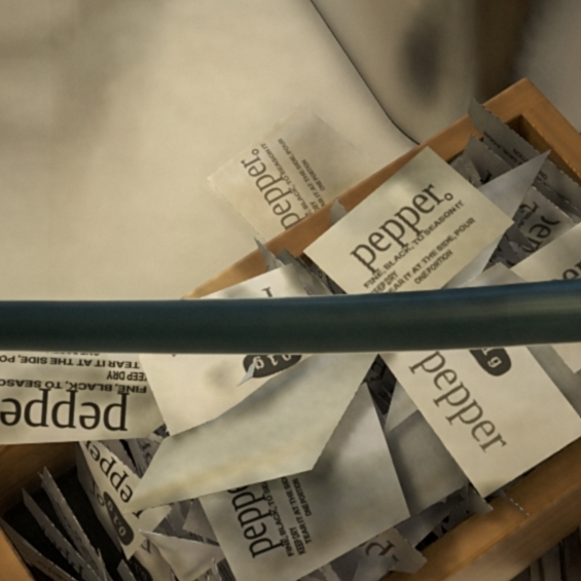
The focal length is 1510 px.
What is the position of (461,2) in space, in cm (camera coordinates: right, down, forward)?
(4.2, -7.1, 37.3)

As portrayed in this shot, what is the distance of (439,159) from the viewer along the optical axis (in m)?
0.351

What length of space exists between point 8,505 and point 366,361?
0.101 meters

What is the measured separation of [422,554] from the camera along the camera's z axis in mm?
318

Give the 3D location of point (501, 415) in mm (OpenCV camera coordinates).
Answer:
(45, 27, 323)

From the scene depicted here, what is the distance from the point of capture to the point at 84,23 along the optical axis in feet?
1.520

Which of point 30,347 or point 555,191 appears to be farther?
point 555,191

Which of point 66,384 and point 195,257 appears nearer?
point 66,384

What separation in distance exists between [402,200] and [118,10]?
0.515ft

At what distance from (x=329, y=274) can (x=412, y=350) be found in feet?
0.445

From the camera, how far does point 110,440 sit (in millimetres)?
352

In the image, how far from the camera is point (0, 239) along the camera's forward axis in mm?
432

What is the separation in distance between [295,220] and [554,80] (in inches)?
3.25

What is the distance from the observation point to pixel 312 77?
0.453 m

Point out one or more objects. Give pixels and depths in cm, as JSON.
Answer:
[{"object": "pepper packet", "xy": [475, 393], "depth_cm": 32.5}, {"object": "dark teal cable", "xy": [362, 322], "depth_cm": 20.5}]

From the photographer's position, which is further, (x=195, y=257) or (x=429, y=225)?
(x=195, y=257)

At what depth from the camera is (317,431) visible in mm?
319

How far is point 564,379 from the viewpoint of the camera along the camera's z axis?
331mm
